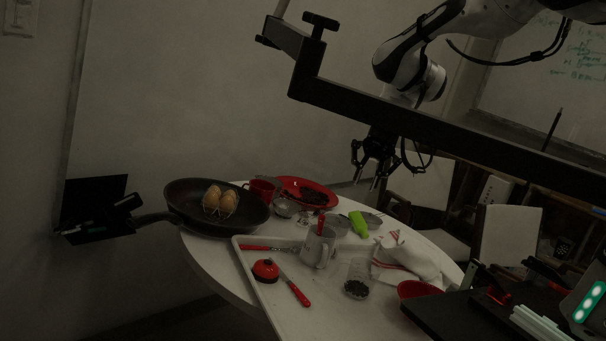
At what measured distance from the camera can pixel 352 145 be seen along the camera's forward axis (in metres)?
1.239

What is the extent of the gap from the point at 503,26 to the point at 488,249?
5.165ft

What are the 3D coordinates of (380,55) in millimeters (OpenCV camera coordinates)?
(175, -258, 1152)

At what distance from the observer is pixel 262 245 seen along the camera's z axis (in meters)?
1.398

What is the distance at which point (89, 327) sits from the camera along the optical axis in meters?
1.767

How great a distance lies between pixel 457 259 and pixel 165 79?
1.728 m

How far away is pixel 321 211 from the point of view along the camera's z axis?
68.36 inches

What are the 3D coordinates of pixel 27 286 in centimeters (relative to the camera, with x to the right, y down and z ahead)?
(-81.3, 34.3, 151.3)

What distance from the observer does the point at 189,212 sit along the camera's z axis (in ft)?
4.823

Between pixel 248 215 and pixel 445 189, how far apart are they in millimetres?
1745

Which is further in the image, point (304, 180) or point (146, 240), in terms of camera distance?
point (304, 180)

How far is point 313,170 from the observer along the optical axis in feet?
7.938

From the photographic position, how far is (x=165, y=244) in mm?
1878

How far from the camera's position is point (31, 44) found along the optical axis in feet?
4.066

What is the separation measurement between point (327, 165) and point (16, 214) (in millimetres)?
1428

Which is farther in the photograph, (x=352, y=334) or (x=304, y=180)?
(x=304, y=180)

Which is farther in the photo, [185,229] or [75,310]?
[75,310]
